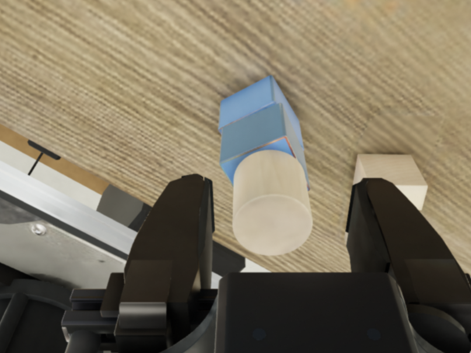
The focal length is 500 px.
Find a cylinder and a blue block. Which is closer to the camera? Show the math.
Cylinder: pixel (275, 198), depth ≈ 17.6 cm
Blue block: pixel (234, 135), depth ≈ 21.5 cm
Comparison: 17.6 < 21.5
Closer to the camera: cylinder
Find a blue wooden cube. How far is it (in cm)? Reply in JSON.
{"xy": [241, 102], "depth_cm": 23.6}
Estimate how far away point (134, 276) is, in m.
0.11
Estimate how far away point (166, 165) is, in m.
0.28
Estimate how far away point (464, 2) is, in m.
0.23
